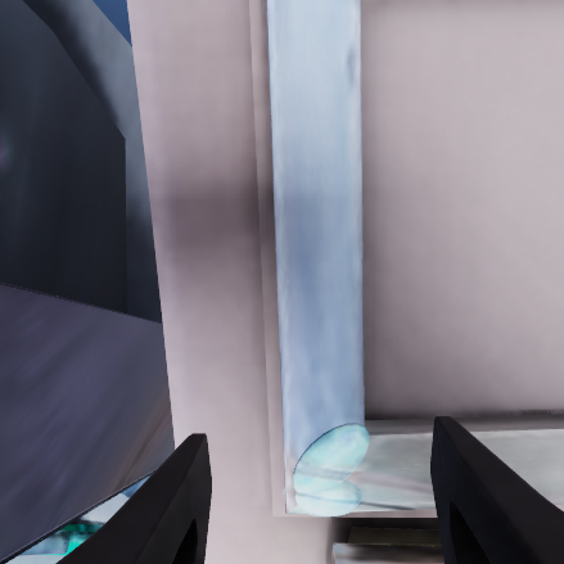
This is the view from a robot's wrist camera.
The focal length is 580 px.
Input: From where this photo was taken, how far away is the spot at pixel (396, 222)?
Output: About 19.2 cm.
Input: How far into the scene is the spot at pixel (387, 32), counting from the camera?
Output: About 17.7 cm.
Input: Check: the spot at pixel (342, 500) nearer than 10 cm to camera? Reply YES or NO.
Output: NO.
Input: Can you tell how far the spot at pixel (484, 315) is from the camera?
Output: About 19.9 cm.
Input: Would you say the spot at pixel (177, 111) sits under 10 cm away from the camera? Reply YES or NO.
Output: NO.
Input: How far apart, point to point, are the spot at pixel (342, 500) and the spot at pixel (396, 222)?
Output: About 9.7 cm.
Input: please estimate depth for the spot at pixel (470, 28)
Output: About 17.6 cm.
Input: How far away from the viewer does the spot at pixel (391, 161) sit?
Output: About 18.7 cm.
